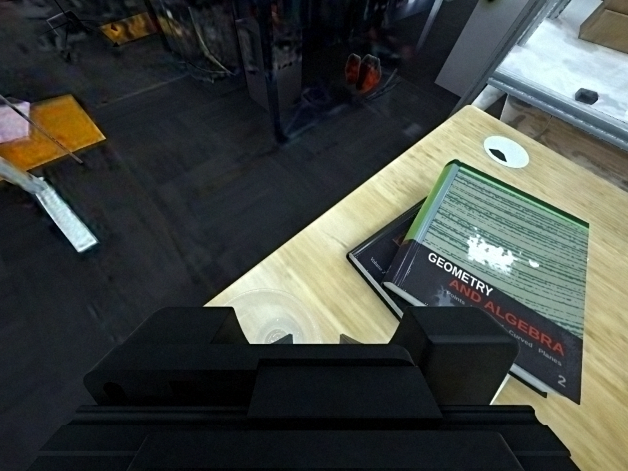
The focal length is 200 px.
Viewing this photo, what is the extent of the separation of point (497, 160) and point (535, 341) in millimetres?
367

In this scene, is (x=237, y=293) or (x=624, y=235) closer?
(x=237, y=293)

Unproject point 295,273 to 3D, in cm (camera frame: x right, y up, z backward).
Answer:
(-2.6, -5.4, -28.2)

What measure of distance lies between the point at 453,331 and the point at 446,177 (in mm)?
323

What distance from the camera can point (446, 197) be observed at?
281 millimetres

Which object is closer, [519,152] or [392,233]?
[392,233]

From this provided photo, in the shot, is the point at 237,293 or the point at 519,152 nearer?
the point at 237,293

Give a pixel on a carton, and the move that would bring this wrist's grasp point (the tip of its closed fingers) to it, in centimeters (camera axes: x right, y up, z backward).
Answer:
[605,27], offset (104.2, 82.0, -56.9)

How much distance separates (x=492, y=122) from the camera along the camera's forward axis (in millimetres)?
468

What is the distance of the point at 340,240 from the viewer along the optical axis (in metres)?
0.31

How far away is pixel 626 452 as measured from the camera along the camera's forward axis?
22.3cm

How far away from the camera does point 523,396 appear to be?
0.783 feet

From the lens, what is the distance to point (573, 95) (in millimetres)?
572

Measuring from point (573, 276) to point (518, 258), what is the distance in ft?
0.21

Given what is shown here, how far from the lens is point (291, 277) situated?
28.0 cm

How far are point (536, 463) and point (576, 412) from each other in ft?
1.27

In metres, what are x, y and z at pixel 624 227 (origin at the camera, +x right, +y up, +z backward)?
(0.557, 0.015, -0.361)

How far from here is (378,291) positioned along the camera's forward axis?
0.907 feet
